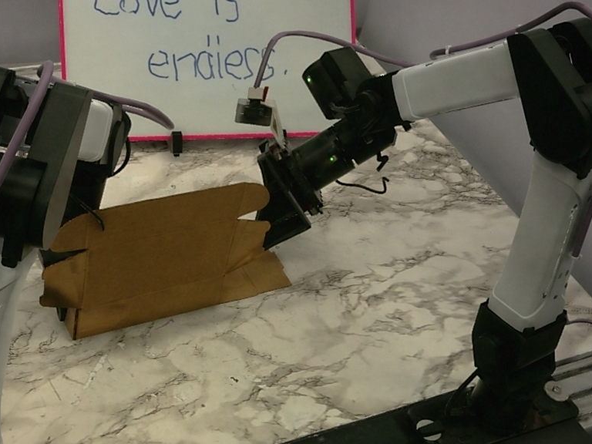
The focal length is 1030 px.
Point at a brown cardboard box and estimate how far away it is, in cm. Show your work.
Position in the image: (145, 256)
Edge pixels: (44, 285), (268, 230)
Size in pixels = √((268 - 44)² + (285 - 230)²) = 231 px
True size ≈ 26.2 cm
Depth = focal length · true size / size in pixels = 1030 · 26.2 / 231 = 116.8 cm
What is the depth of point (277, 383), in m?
1.145
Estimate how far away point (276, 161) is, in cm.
116.4
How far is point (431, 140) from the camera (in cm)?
155.4
